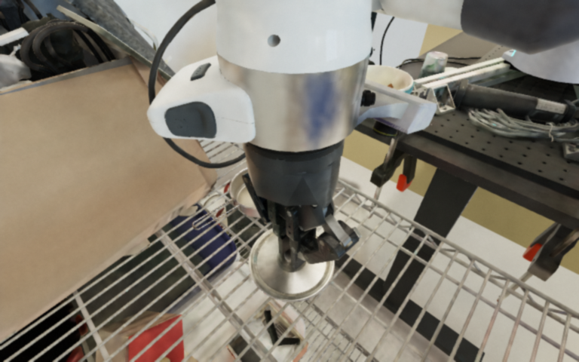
[request] Depth reading at the spot at (7, 202)?
[reply] 0.289 m.
[request] Depth to the metal bowl near (236, 185), please.
[reply] 0.441 m.
[request] The metal bowl near (236, 185) to the spot at (482, 104), how far?
[reply] 0.472 m.
[request] What's the z-distance of the spot at (482, 104) from the camera?
[reply] 0.501 m.
[request] Quick one: depth of the spot at (473, 126)?
[reply] 0.483 m.
[request] Give an estimate of the distance between the spot at (7, 202) and the spot at (130, 327).
[reply] 0.278 m.
[request] Determine whether the spot at (47, 295) or the spot at (130, 327) is closer to the camera.
[reply] The spot at (47, 295).
[request] How long would a straight line from the spot at (577, 74) to the spot at (47, 295) be?
[reply] 0.870 m.
